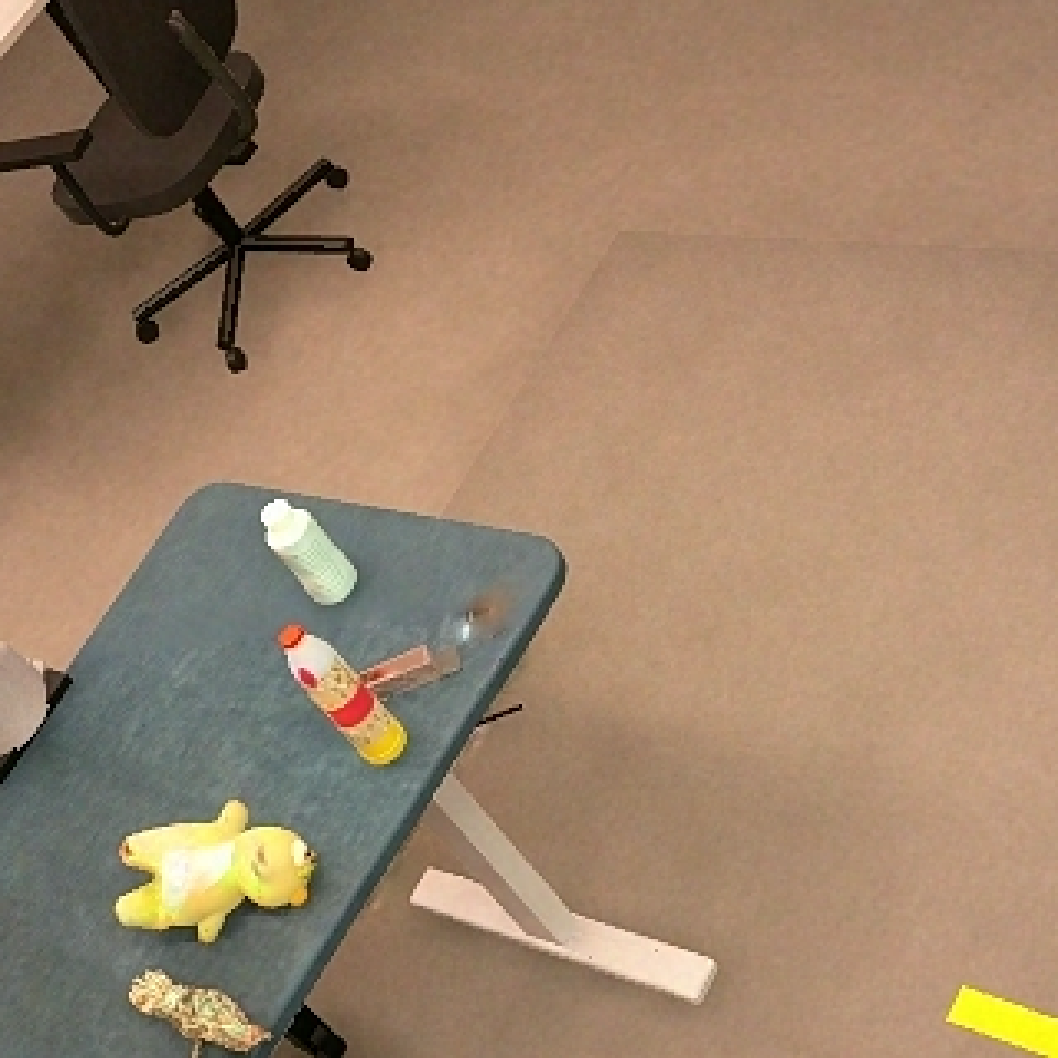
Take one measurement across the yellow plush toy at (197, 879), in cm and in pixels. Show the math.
Physical size ~ 23.3 cm
Endpoints: (115, 908), (303, 843)
Apparent size = sqrt((303 - 115)**2 + (908 - 843)**2) = 199 px
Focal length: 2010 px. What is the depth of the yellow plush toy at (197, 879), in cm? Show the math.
Depth = focal length * physical size / apparent size = 2010 * 23.3 / 199 = 235.3 cm
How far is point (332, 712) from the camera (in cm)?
230.2
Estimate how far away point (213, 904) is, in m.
2.293
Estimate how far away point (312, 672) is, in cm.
225.2
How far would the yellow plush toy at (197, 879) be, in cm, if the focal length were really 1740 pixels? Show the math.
Depth = focal length * physical size / apparent size = 1740 * 23.3 / 199 = 203.7 cm
